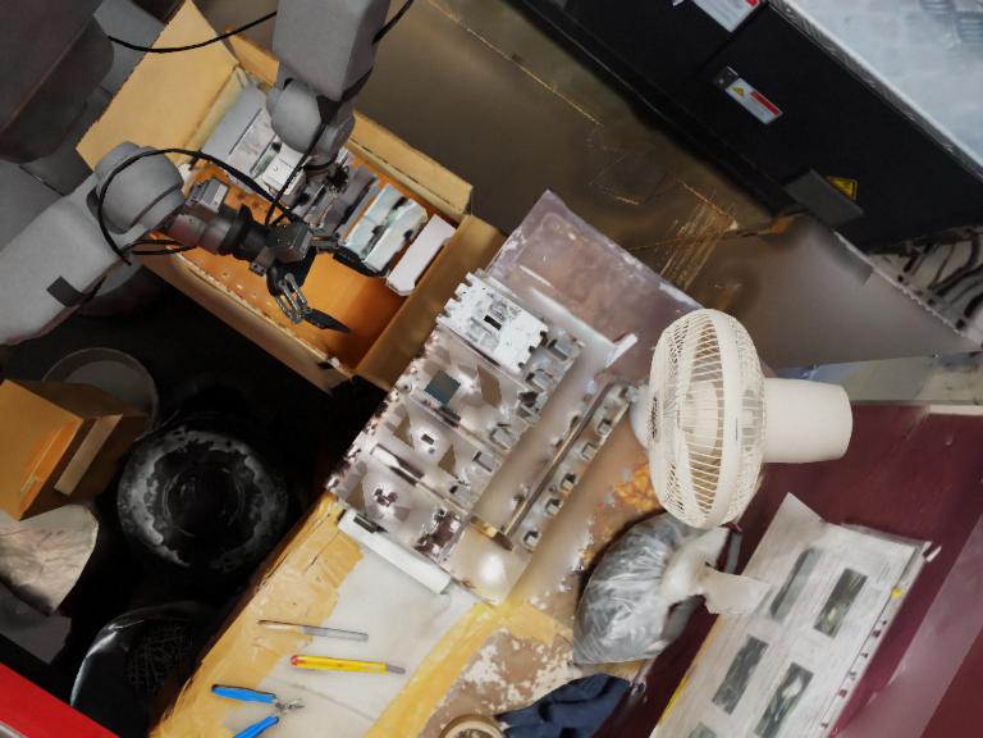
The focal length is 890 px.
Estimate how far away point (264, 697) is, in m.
1.220
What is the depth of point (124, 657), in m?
1.779
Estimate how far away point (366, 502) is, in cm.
120.2
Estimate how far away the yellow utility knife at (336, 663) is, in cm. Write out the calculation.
Real size ≈ 15.6 cm
Opposite edges: (290, 661), (403, 668)
Size in pixels = sqrt((403 - 290)^2 + (668 - 661)^2) = 113 px
Depth = focal length * real size / size in pixels = 890 * 15.6 / 113 = 122.9 cm
